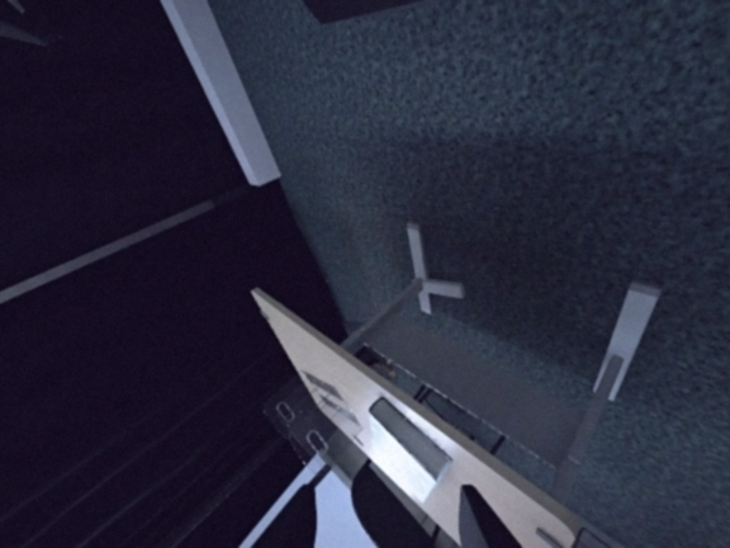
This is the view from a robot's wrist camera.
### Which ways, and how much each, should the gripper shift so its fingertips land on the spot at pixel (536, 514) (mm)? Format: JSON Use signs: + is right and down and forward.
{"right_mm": 179, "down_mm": 299, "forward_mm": 236}

